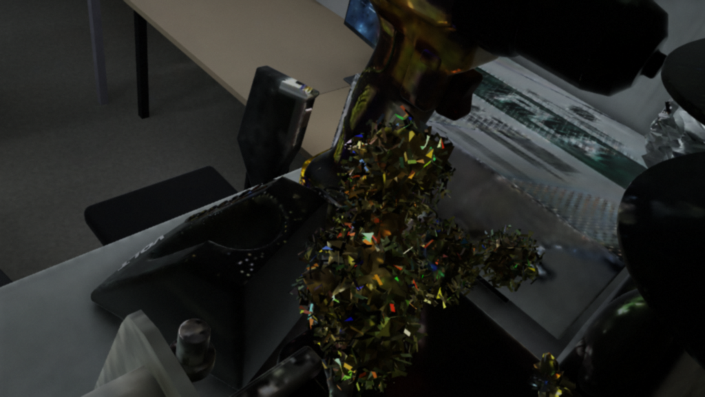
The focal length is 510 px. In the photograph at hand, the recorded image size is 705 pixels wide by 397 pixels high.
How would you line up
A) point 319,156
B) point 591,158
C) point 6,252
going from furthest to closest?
point 6,252 → point 591,158 → point 319,156

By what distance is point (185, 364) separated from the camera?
0.533ft

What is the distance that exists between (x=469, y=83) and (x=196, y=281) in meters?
0.16

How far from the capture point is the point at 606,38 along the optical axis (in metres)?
0.20

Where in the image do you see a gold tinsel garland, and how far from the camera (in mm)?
(366, 298), 162 mm

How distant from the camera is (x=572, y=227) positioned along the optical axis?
297 millimetres

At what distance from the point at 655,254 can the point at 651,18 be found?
3.59 inches

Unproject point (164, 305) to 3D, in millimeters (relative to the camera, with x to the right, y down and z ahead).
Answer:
(-91, 52, 249)

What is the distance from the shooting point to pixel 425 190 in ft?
0.57

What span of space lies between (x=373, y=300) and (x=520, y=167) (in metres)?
0.20

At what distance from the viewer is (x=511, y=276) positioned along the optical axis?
0.23 meters

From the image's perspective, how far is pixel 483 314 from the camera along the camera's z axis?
0.24m

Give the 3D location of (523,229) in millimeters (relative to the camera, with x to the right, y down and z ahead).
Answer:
(107, 19, 319)

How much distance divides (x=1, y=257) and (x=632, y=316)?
214.2 cm

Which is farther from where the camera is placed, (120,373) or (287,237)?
(287,237)

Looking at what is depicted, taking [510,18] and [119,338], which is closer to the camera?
[119,338]

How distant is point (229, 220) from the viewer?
0.29 metres

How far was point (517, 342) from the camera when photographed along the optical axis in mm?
237
